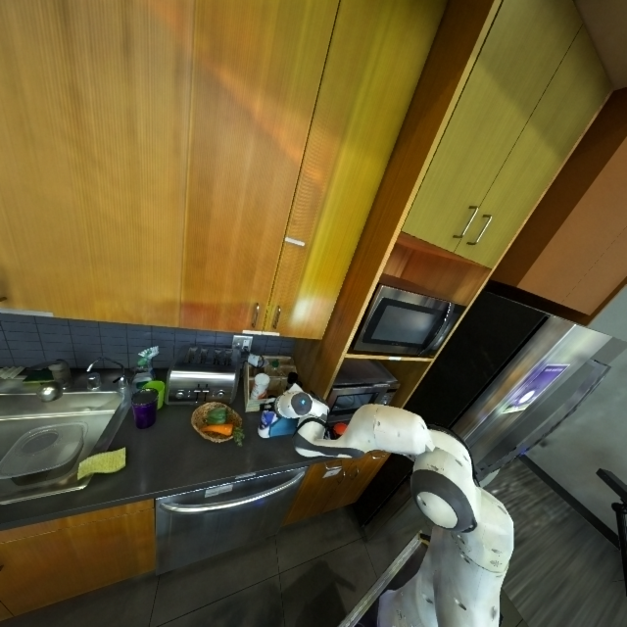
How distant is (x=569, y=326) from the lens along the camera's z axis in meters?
0.69

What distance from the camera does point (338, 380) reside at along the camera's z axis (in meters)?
1.04

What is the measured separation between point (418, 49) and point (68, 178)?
103.2 cm

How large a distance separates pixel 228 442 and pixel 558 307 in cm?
216.0

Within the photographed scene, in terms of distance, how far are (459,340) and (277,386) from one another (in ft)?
3.36

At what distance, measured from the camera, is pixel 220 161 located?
1.829ft

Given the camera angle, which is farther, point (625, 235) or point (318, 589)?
point (318, 589)

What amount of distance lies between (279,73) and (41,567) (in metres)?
1.76

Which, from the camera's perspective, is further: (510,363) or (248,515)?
(248,515)

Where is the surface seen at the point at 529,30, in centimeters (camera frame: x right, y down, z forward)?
(54.1, -70.8, 49.1)

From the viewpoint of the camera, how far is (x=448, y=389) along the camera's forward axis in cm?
100.4

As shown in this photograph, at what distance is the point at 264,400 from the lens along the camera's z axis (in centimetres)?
102.0

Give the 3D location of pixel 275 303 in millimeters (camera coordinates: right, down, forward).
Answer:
(-157, -43, 817)

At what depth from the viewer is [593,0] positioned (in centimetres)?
48.3

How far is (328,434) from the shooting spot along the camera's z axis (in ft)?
3.25

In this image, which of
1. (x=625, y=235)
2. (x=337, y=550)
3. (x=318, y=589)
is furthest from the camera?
(x=337, y=550)

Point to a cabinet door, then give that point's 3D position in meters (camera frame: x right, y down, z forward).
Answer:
[48,575], at (-0.977, 0.966, 0.723)

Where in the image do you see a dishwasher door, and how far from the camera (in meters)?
[182,537], 0.851 meters

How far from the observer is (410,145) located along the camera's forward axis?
2.019 ft

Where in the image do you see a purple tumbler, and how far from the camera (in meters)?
[148, 400], 0.836 meters
